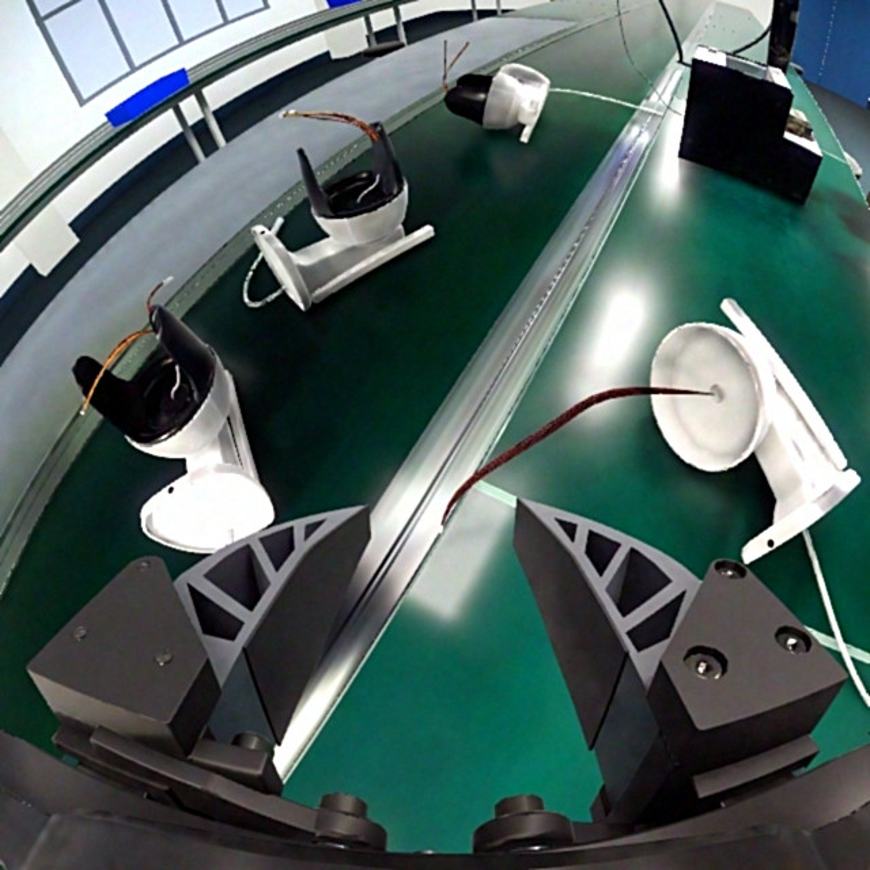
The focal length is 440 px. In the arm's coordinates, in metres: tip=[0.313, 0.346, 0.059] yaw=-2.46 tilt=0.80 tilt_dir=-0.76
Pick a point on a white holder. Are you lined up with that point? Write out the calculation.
White holder: at (722, 396)
Where the gripper would land if lowered vertically: (474, 595)
Offset right in the image ≈ 0.166 m
Offset up in the image ≈ 0.100 m
Image right, in the arm's axes = (cos(yaw), sin(yaw)) = (cos(-2.46), sin(-2.46)) = (-0.777, -0.630)
Image up, in the arm's axes = (-sin(yaw), cos(yaw)) = (0.630, -0.777)
Move = offset right × image right + offset up × image up = 0.166 × (-0.777, -0.630) + 0.100 × (0.630, -0.777) = (-0.066, -0.182) m
Goal = tip + move = (0.313, 0.346) + (-0.066, -0.182) = (0.247, 0.164) m
Length of the move = √((-0.066)² + (-0.182)²) = 0.194 m
Lined up (within 0.02 m)? 0.194 ≥ 0.02, so no
